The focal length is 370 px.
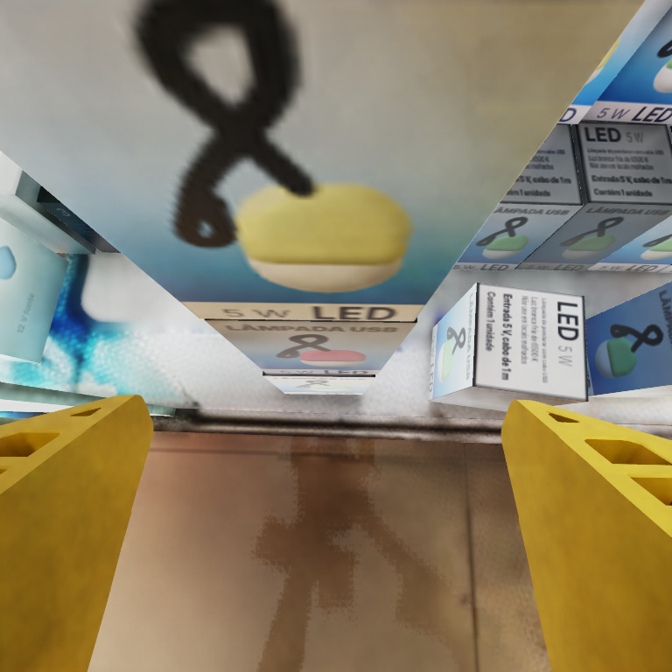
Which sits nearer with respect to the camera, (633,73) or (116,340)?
(633,73)

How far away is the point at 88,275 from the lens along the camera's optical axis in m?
0.309

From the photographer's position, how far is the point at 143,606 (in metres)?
0.333

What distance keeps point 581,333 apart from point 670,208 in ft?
0.350

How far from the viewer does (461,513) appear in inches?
13.92

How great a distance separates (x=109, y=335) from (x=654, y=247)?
16.71 inches

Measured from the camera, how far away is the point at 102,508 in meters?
0.080

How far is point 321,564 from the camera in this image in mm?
342

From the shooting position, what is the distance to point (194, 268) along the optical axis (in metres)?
0.070

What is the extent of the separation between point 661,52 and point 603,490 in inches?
10.04

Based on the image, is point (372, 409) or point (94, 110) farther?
point (372, 409)

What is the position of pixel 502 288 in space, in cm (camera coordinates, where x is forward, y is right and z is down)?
(20.6, 9.4, -2.7)

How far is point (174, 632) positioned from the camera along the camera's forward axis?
1.076ft

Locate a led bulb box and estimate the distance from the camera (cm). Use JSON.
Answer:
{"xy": [612, 203], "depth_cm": 22.1}

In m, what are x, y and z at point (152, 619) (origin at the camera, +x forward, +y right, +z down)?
(0.330, -0.165, 0.254)

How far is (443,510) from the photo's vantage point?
1.162 ft

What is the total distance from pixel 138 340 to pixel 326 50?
31.0 cm
